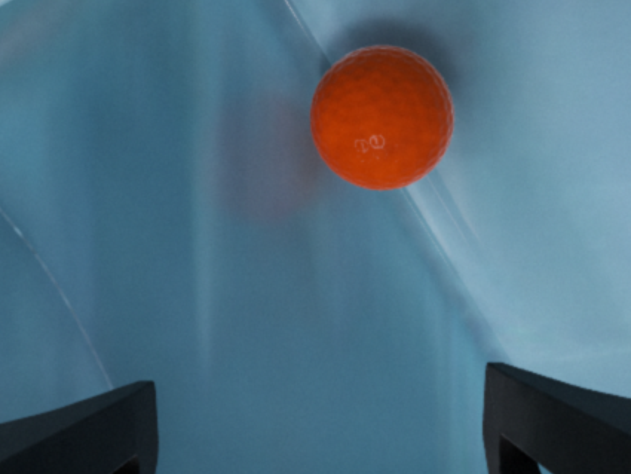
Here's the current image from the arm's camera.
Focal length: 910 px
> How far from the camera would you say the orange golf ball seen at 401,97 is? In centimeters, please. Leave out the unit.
25
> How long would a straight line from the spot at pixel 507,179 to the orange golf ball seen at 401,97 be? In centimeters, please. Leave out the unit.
7
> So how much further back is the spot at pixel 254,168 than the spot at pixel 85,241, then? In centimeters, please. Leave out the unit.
5
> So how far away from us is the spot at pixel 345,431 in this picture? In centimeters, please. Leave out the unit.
27
